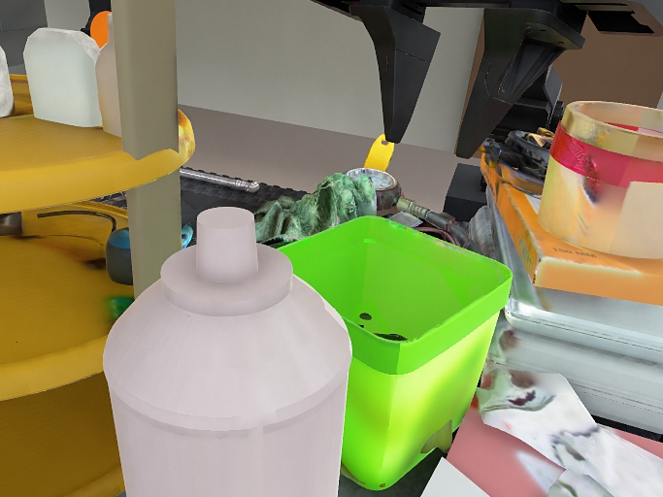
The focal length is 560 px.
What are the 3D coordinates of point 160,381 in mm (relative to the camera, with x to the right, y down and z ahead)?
(-39, 30, 124)

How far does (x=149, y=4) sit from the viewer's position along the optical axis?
0.719 feet

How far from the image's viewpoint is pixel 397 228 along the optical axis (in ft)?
1.29

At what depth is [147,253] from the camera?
25.7cm

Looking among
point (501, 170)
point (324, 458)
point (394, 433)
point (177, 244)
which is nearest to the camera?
point (324, 458)

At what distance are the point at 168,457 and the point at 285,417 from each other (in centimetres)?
3.0

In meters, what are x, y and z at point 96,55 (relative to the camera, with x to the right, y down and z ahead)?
(-0.118, -0.097, 0.274)

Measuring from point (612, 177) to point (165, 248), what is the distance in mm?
270

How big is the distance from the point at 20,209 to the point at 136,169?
52mm

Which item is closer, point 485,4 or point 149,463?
point 149,463

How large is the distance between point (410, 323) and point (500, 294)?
0.307ft

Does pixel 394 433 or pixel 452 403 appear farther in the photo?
pixel 452 403

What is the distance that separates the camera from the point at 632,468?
339 millimetres

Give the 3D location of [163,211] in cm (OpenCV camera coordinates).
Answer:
(-8.1, -1.8, 26.3)

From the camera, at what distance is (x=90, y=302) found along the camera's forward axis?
291 mm

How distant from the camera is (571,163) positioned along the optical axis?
380 millimetres

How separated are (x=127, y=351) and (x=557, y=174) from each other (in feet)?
1.10

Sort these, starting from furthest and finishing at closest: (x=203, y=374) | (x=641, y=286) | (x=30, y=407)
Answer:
1. (x=641, y=286)
2. (x=30, y=407)
3. (x=203, y=374)

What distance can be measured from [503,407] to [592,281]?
0.320 feet

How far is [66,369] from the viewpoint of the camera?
24.0 cm

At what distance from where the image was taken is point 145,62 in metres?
0.23

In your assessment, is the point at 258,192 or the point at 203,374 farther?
the point at 258,192

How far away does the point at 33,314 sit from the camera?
0.27 meters
